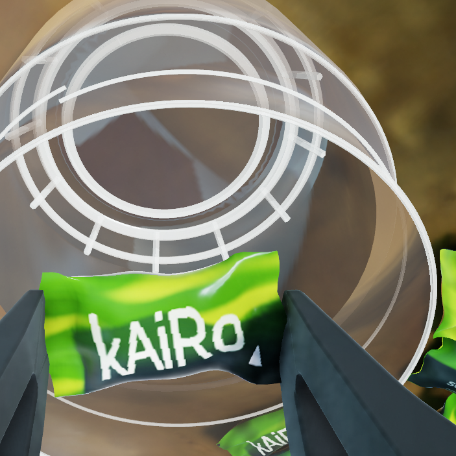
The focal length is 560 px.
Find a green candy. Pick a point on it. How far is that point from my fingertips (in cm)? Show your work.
Where the fingertips would meet: pixel (163, 312), depth ≈ 10.6 cm
Green candy: pixel (91, 338), depth ≈ 10.0 cm
Forward = object depth − fingertip depth = 10.0 − 10.6 = -0.6 cm
Right of the fingertips ≈ -1.3 cm
Down from the fingertips ≈ 0.3 cm
Total distance = √(forward² + right² + down²) = √((-0.6)² + (-1.3)² + 0.3²) = 1.5 cm
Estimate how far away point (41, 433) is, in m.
0.10
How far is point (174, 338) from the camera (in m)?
0.10
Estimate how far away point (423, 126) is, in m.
0.17
